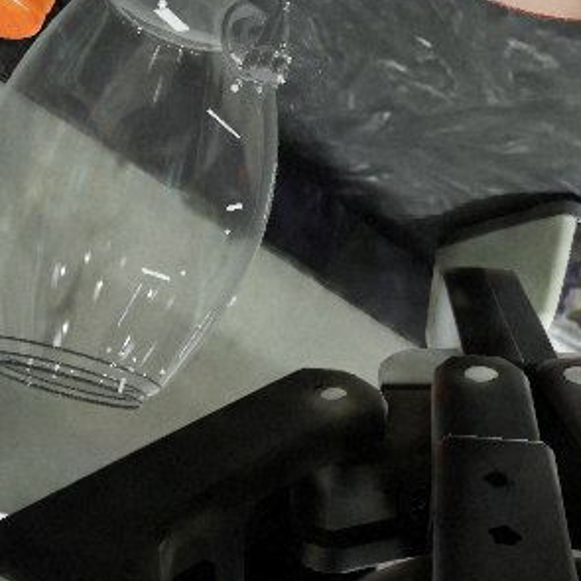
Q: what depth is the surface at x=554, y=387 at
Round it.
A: 0.12 meters
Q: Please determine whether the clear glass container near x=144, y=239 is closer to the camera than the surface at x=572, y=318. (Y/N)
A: Y
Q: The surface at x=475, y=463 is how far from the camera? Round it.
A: 0.10 meters
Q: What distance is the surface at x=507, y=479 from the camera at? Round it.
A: 0.10 meters
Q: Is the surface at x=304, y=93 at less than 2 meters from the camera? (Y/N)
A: Y
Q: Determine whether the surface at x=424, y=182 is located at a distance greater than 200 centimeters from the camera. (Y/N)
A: N
